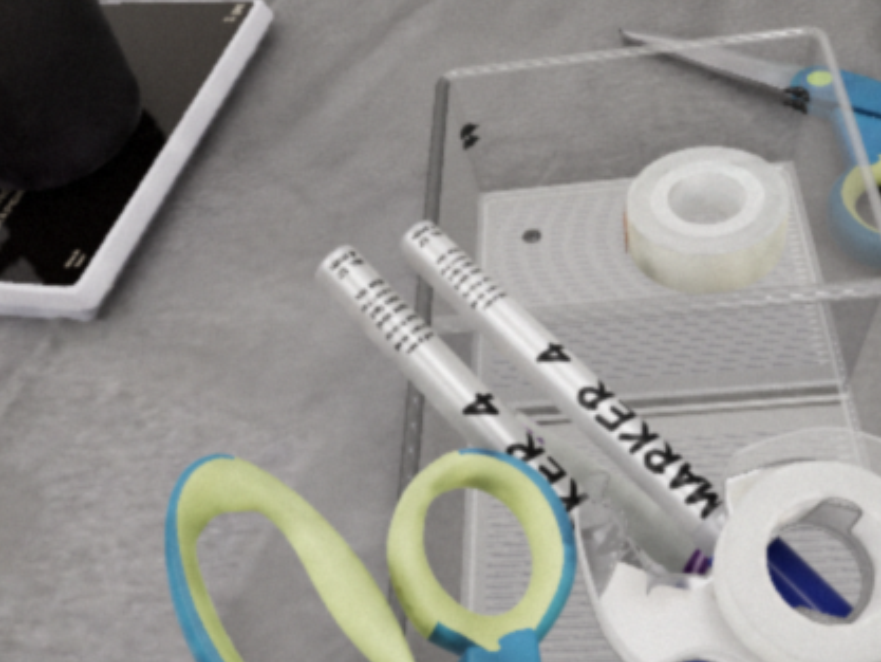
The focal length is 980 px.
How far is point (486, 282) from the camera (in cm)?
26.2
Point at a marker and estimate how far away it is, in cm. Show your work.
Location: (394, 314)
Endpoints: (435, 408), (472, 372)
Apparent size = sqrt((472 - 435)**2 + (408 - 372)**2) = 52 px
True size ~ 1.3 cm
Distance from the camera = focal length * true size / apparent size = 980 * 1.3 / 52 = 24.5 cm
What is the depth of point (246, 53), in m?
0.446
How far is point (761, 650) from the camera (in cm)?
20.9
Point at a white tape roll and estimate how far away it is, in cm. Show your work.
Location: (651, 235)
Endpoints: (623, 219), (788, 219)
Apparent size = 788 - 623 = 165 px
True size ~ 5.3 cm
Distance from the camera = focal length * true size / apparent size = 980 * 5.3 / 165 = 31.5 cm
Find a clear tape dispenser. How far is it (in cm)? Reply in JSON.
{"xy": [778, 485], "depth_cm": 20.9}
